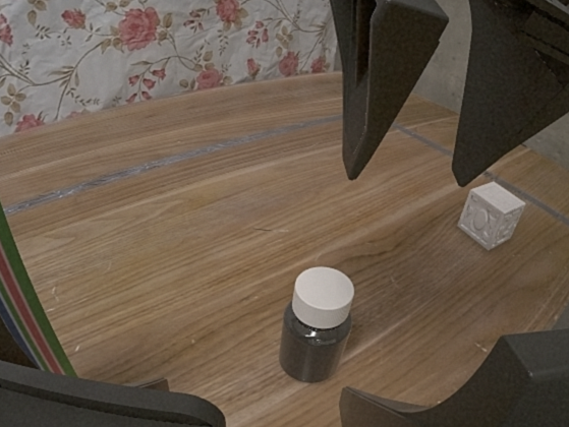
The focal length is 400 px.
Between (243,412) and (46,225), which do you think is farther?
(46,225)

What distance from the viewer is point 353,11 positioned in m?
0.14

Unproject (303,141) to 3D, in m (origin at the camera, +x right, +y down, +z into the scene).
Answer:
(0.030, -0.110, 0.604)

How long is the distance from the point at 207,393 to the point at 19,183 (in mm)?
399

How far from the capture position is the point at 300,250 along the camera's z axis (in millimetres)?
394

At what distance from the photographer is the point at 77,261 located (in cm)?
35.0

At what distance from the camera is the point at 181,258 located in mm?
370

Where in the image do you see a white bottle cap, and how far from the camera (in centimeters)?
(314,288), 24.0 centimeters

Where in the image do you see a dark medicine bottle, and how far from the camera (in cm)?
(316, 354), 24.5 cm

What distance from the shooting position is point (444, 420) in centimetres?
6.8

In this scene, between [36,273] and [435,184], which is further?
[435,184]

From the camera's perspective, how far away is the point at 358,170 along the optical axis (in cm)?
15.0

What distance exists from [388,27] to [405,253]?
336mm

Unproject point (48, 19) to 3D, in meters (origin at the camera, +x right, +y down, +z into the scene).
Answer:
(-0.404, -0.336, 0.546)

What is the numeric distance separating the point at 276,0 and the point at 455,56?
1.364 ft

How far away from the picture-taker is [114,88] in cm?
67.8

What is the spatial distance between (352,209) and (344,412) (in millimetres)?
333

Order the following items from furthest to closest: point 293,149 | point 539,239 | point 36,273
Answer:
point 293,149
point 539,239
point 36,273

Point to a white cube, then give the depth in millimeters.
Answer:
[493, 205], 395 millimeters

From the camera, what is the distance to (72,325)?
0.946ft
